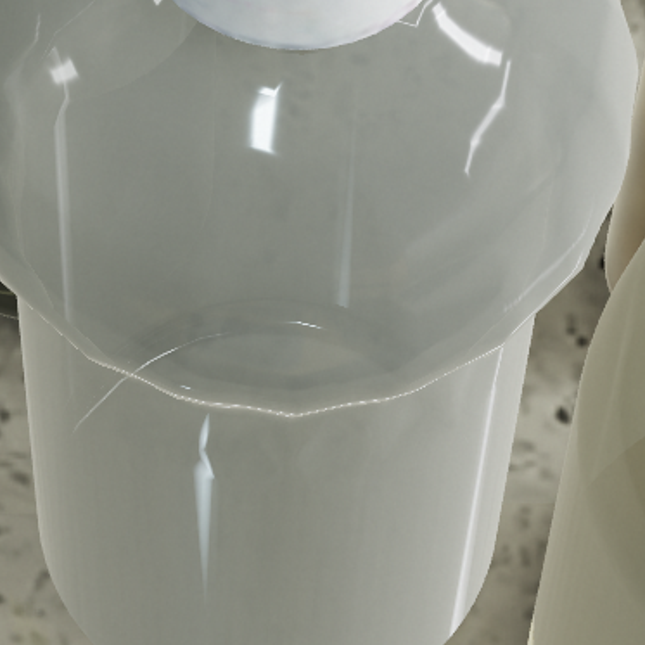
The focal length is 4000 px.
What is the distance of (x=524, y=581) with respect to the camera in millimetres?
662

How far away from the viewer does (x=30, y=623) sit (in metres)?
0.657

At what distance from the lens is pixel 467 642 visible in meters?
0.657

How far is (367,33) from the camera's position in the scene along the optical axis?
19.00 inches

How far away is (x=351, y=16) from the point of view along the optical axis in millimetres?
477

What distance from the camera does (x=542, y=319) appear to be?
683 millimetres

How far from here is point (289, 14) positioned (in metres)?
0.475

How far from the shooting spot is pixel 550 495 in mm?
669

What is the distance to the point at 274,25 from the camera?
47.7 centimetres
